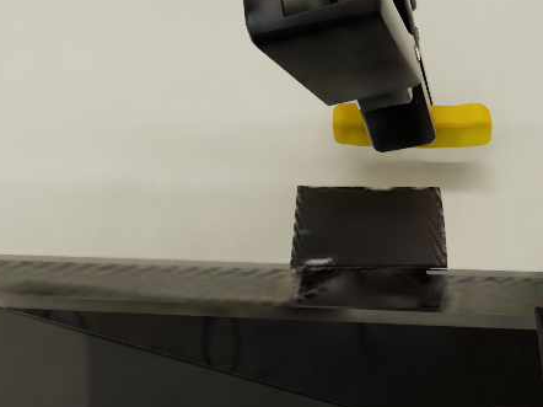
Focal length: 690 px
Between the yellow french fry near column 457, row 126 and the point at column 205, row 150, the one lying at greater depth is the point at column 205, row 150.
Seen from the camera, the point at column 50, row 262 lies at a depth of 23.7 centimeters.
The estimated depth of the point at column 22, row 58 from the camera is 31.1 centimeters.
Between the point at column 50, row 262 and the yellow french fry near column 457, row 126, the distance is 14.4 centimeters.
